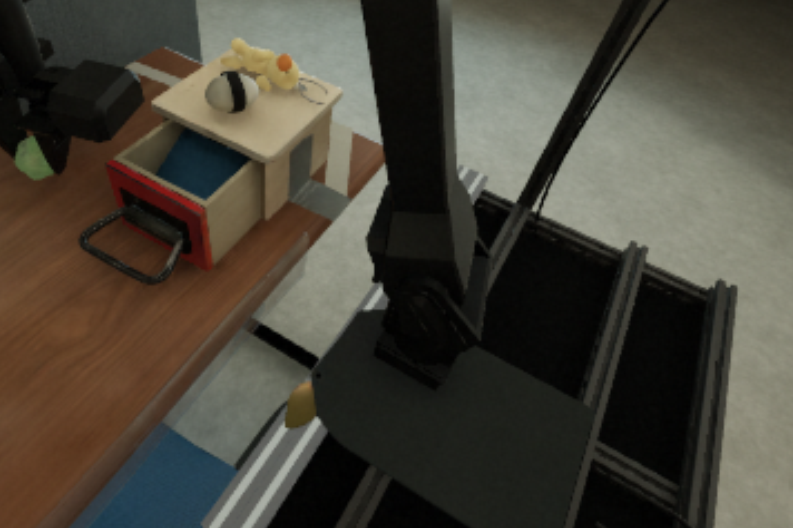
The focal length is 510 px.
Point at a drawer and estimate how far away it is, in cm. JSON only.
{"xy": [139, 186], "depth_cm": 47.7}
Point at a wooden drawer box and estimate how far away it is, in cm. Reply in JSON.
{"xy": [263, 130], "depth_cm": 51.2}
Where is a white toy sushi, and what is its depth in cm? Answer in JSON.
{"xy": [221, 96], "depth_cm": 49.4}
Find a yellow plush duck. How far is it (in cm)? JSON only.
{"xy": [263, 61], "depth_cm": 55.4}
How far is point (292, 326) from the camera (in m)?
1.262
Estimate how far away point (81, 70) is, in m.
0.359
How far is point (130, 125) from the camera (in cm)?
65.8
